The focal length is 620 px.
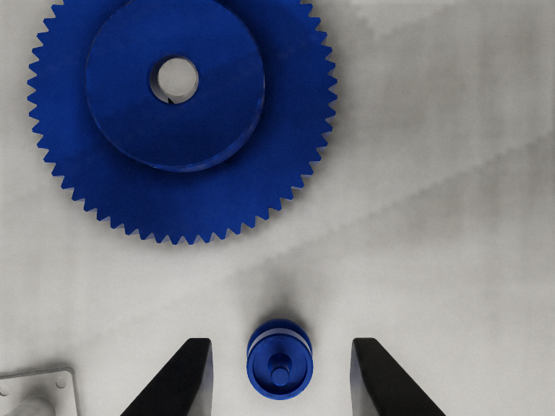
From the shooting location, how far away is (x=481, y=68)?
0.136 m

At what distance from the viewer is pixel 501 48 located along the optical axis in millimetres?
136

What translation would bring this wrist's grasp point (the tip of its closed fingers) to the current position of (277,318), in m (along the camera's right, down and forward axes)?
(-0.001, -0.004, 0.021)

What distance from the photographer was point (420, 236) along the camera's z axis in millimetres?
136

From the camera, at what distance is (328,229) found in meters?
0.136

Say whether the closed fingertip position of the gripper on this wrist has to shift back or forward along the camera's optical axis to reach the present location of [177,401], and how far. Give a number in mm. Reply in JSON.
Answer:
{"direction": "back", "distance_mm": 23}

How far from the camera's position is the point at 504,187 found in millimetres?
136

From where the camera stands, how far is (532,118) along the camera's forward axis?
0.447ft

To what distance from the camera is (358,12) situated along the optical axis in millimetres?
136

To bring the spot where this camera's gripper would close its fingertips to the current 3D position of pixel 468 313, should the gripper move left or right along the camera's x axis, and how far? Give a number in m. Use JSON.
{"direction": "right", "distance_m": 0.041}

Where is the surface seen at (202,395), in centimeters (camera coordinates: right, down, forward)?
(-1.2, 3.0, 10.0)

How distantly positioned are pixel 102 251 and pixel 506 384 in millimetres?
93

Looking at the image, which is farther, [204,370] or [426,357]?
[426,357]

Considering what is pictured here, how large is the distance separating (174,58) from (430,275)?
7.1 centimetres

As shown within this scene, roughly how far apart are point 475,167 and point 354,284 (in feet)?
0.121

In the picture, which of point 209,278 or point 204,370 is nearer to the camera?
point 204,370

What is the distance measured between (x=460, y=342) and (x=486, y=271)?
1.7 cm

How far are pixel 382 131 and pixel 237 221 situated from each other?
0.038 m

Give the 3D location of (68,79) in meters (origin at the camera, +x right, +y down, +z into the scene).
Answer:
(-0.042, -0.026, 0.126)

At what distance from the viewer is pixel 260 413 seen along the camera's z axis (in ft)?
0.446

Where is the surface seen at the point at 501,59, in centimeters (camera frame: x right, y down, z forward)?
(4.9, -3.3, 13.6)

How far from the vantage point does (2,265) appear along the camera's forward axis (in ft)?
0.446

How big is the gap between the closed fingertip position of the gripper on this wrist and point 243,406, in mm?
27

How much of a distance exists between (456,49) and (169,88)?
2.51 inches

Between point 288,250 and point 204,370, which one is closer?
point 204,370
